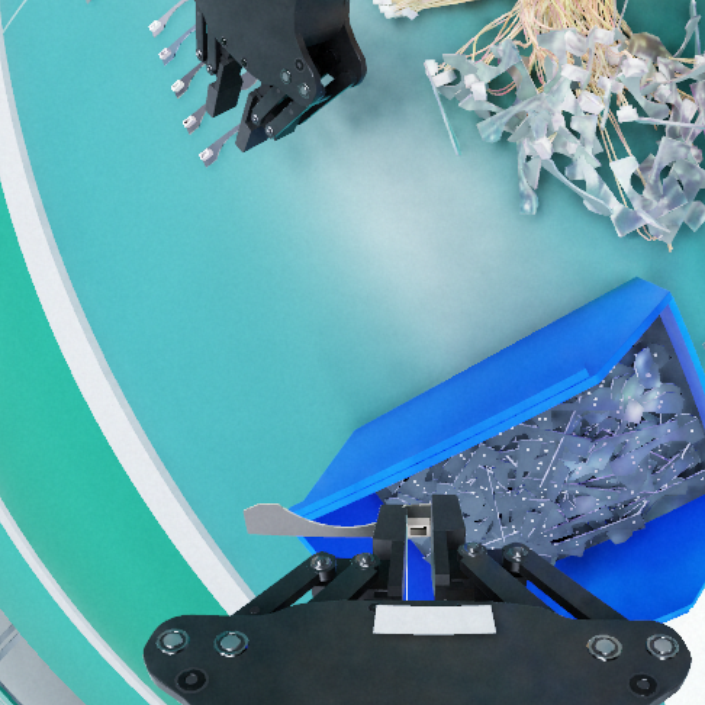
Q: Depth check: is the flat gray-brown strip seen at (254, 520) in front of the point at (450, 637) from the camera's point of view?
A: No
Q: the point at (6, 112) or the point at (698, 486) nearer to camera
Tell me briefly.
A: the point at (698, 486)
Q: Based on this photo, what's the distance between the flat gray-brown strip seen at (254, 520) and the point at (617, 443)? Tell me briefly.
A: approx 16.5 cm
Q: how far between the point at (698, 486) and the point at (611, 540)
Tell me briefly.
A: roughly 5.8 cm
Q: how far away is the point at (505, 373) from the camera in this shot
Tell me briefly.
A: Depth: 18.7 cm.
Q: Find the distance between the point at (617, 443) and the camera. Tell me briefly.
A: The depth is 18.6 cm.
